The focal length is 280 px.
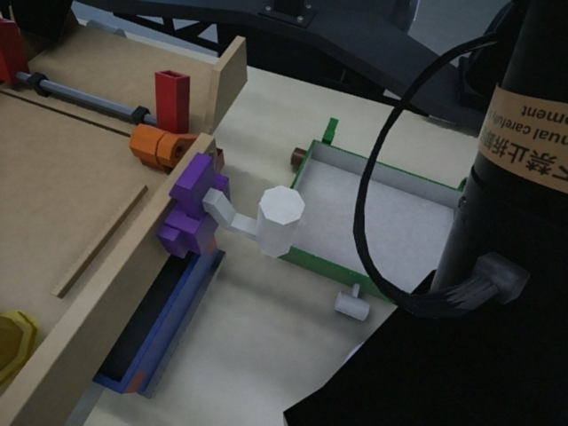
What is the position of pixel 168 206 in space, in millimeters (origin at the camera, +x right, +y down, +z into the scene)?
(-46, -3, 110)

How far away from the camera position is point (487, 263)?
0.202 ft

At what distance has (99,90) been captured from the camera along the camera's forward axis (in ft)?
0.554

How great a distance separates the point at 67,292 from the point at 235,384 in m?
0.137

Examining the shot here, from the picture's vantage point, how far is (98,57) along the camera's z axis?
0.183m

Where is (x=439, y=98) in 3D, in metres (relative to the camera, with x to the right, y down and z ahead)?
(0.198, -0.146, 0.352)

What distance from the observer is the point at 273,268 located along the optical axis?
0.246 m

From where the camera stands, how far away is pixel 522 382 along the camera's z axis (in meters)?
0.069

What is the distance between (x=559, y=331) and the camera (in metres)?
0.058

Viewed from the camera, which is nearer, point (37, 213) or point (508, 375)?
point (508, 375)

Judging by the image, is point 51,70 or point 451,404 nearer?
point 451,404

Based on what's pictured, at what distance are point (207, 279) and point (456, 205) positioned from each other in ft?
0.844

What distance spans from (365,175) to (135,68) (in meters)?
0.179

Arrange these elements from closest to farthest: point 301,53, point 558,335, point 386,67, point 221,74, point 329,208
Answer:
point 558,335, point 221,74, point 329,208, point 386,67, point 301,53

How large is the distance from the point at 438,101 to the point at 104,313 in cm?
40.0

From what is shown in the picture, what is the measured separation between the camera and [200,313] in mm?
220

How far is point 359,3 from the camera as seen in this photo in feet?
1.681

